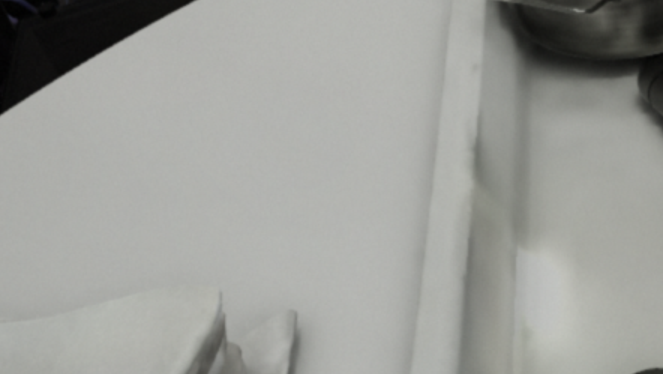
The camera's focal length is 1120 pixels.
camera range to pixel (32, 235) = 40.2 cm
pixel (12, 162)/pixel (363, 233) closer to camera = pixel (363, 233)
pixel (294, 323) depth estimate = 32.3 cm
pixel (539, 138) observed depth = 35.5 cm
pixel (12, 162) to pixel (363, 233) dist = 15.9 cm
